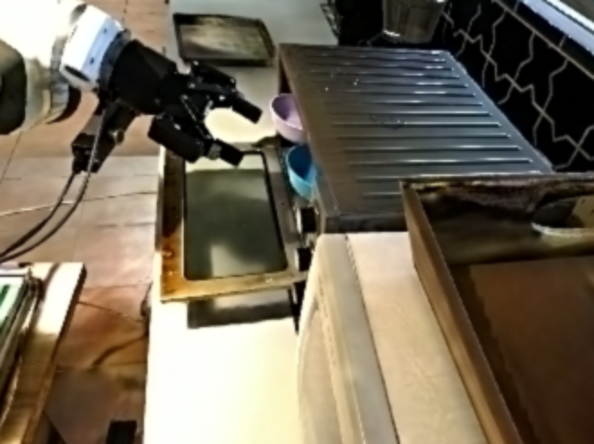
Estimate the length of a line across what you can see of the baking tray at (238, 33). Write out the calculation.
True size ≈ 26.2 cm
Opposite edges: (176, 39), (273, 41)
Size in pixels = √((273 - 176)² + (41 - 39)²) = 97 px
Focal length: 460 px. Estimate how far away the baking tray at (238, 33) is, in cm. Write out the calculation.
Distance from the camera = focal length × true size / size in pixels = 460 × 26.2 / 97 = 124.2 cm
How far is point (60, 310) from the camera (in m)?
0.799
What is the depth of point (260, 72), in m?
1.195
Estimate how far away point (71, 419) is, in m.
1.417
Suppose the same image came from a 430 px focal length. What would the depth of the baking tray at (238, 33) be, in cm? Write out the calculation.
Distance from the camera = focal length × true size / size in pixels = 430 × 26.2 / 97 = 116.1 cm
